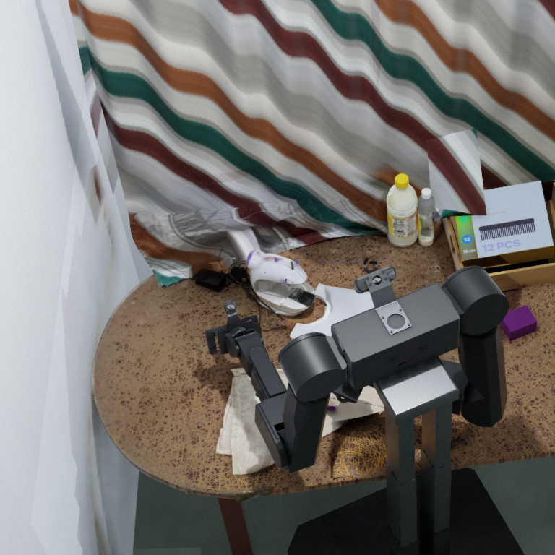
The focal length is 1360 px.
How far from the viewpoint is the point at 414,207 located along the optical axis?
3772 mm

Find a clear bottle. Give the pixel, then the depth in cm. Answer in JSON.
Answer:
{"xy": [423, 219], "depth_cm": 379.1}

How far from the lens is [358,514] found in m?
3.969

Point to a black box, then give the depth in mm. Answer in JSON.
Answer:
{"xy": [204, 277], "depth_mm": 3872}

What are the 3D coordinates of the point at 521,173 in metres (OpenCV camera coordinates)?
(0.699, -0.299, 3.904)

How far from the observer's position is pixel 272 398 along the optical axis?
10.860ft

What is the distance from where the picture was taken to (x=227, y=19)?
10.584ft

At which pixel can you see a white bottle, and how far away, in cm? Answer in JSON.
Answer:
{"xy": [406, 201], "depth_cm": 374.3}

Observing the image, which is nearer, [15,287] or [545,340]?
[15,287]

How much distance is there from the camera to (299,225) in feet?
12.857

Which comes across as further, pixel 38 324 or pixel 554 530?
pixel 554 530

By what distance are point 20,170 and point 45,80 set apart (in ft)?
1.212

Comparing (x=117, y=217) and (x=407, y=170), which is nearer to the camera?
(x=407, y=170)

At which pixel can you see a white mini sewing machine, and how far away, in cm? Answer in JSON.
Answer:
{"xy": [275, 287], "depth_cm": 378.7}

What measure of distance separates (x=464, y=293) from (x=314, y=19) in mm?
807

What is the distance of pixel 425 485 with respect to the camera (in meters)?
3.414

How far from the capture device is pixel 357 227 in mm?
3938

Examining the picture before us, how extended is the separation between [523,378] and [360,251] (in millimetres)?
612

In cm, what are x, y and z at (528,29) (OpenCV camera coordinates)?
(63.1, -62.4, 342.4)

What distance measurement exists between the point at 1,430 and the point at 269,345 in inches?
41.82

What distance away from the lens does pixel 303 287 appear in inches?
148.36
